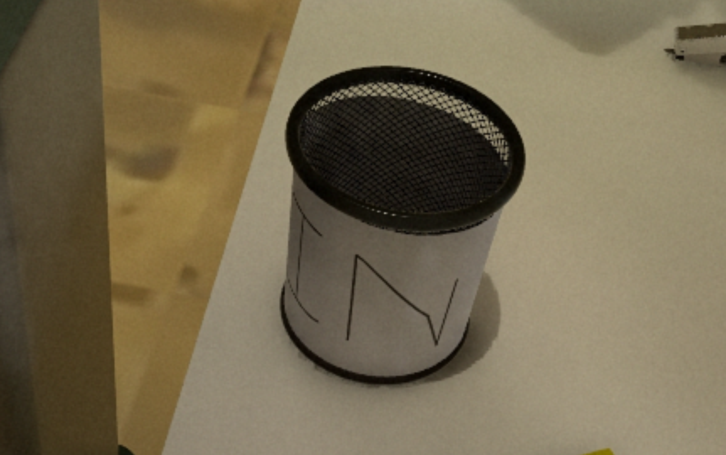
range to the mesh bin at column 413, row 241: 0.418 m
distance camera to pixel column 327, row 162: 0.486 m
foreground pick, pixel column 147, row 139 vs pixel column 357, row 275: pixel column 357, row 275
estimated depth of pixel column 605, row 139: 0.617 m
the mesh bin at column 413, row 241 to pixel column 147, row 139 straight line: 1.798 m
